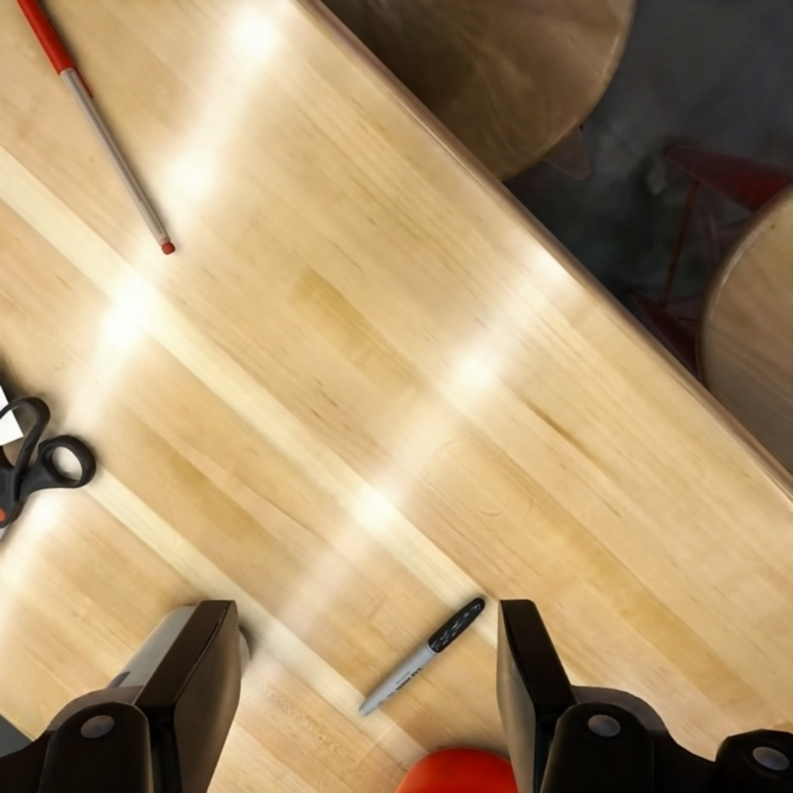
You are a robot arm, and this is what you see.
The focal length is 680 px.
Lining my fingers up with the pen seen at (116,157) takes a sideways move of 14.9 centimetres to the left.
Lining my fingers up with the black scissors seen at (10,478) takes a sideways move of 25.7 centimetres to the left.
Lining my fingers up with the marker seen at (404,671) takes a sideways move of 1.1 centimetres to the right.
